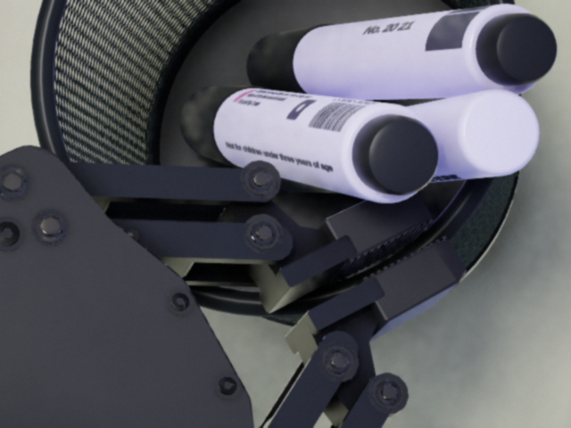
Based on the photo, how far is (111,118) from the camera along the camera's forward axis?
0.499m

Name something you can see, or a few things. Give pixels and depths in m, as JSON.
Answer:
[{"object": "white marker", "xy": [480, 34], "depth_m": 0.403}, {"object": "black mesh pen holder", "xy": [186, 69], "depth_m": 0.545}]

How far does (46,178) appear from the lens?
1.335ft

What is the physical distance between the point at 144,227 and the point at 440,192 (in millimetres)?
135

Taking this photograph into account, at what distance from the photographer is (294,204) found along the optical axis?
0.538 meters

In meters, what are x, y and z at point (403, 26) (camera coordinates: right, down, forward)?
(0.022, -0.035, 0.439)

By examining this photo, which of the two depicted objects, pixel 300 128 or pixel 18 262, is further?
pixel 300 128

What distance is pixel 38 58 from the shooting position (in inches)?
17.54

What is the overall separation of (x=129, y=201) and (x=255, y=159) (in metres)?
0.056

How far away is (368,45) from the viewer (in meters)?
0.453

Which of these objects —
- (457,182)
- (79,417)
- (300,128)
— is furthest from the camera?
(457,182)

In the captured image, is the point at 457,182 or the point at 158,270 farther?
the point at 457,182

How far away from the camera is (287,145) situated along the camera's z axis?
0.437 meters

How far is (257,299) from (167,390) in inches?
1.55

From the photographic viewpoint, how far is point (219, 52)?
54.4cm

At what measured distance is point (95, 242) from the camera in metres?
0.405

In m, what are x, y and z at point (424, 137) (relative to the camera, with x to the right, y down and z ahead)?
(0.023, -0.013, 0.396)
